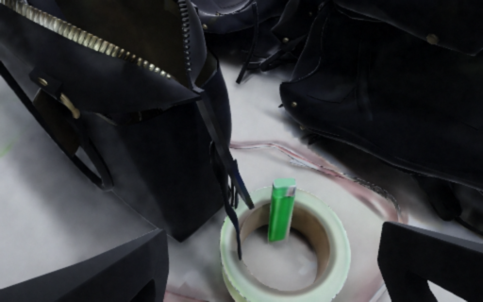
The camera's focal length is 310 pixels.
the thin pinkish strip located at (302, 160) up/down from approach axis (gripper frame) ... down by 72 millimeters
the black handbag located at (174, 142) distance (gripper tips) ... 129 millimeters
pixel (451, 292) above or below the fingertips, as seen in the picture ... below
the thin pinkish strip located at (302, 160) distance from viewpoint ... 375 millimeters
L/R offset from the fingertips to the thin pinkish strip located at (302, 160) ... right by 64 millimeters
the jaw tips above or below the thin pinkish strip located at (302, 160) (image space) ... below
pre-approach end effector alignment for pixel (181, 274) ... left by 67 millimeters and down by 152 millimeters
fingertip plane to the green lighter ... 175 millimeters
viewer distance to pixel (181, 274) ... 303 millimeters
